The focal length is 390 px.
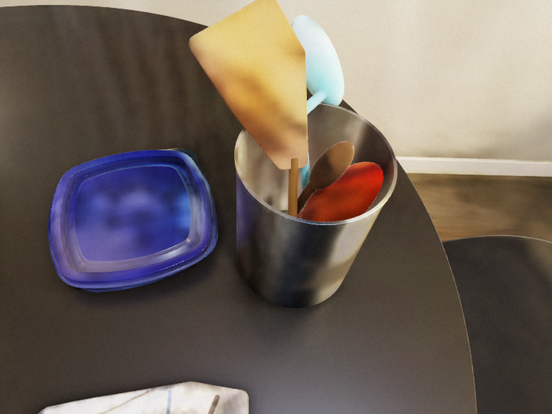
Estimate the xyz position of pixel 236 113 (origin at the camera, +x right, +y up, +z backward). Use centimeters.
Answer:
(-3.1, 7.4, -30.9)

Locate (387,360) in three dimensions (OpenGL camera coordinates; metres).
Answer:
(0.112, -0.155, -0.396)

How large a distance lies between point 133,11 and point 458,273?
787 mm

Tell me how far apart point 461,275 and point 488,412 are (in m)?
0.239

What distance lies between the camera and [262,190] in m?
0.433

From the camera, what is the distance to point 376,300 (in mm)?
432

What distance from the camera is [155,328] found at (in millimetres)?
396

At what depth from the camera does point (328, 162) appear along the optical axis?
0.310 metres

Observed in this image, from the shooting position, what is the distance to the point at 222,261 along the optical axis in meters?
0.444

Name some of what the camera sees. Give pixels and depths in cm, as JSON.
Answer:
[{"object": "small wooden spoon", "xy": [341, 158], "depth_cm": 29.8}, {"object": "blue lid", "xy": [157, 233], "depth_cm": 42.7}, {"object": "wooden spatula", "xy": [259, 95], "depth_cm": 30.7}]

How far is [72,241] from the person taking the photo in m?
0.418

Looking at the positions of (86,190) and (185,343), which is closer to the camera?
(185,343)

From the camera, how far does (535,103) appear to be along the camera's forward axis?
1.296 meters

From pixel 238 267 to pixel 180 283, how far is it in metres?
0.064

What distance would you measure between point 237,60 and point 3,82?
479 millimetres

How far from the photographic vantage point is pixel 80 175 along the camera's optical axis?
1.525ft

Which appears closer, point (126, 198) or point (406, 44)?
point (126, 198)

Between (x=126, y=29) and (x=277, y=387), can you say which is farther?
(x=126, y=29)
